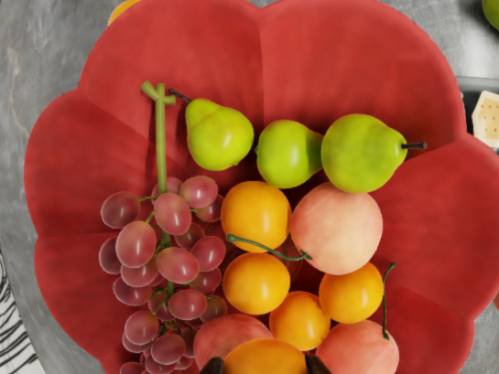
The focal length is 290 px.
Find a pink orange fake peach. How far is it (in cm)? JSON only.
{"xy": [341, 221], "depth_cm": 10.6}
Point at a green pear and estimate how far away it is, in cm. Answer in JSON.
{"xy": [348, 165], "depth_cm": 10.0}
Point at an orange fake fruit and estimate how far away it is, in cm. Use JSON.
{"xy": [265, 288], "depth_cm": 12.2}
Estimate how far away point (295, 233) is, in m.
0.12
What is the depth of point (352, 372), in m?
0.10
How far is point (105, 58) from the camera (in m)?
0.11
